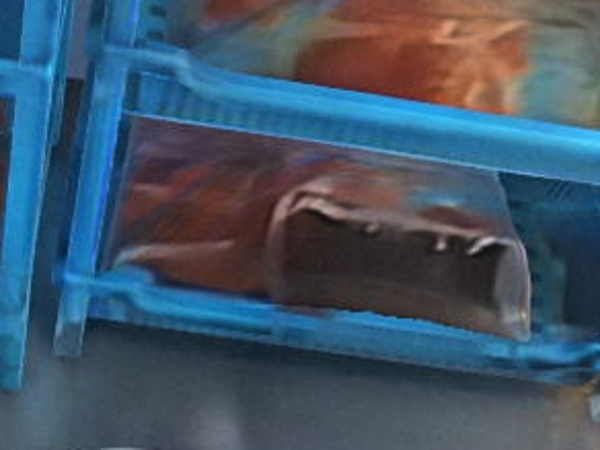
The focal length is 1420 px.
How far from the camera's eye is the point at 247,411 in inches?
27.26

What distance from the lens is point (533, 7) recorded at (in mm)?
717

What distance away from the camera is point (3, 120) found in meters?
0.572

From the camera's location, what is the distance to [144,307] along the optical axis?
669mm

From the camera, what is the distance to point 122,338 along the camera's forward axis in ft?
2.332

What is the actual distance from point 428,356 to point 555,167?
12.1cm

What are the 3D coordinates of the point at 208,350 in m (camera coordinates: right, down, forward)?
(-0.046, 0.063, 0.717)

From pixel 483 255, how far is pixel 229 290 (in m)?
0.133

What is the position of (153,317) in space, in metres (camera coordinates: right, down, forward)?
(-0.072, 0.045, 0.692)

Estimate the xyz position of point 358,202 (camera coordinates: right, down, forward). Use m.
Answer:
(0.030, -0.012, 0.733)

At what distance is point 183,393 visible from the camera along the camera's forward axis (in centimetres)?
69.3

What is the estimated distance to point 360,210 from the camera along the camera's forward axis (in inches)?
28.61

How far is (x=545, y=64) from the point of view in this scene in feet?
2.227

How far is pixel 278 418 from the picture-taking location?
0.694m

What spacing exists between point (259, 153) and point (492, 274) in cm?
14.3
